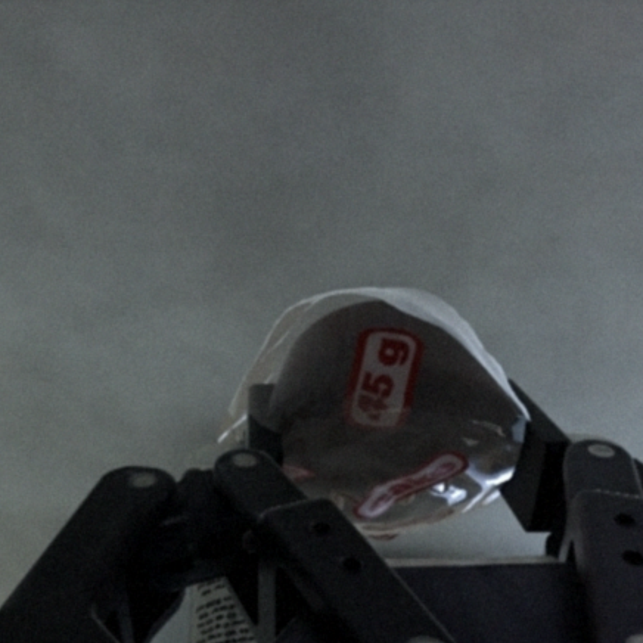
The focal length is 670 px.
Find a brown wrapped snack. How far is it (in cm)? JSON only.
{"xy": [393, 376], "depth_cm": 12.8}
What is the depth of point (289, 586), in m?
0.103
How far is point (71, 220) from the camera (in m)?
0.176
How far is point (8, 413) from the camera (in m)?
0.243
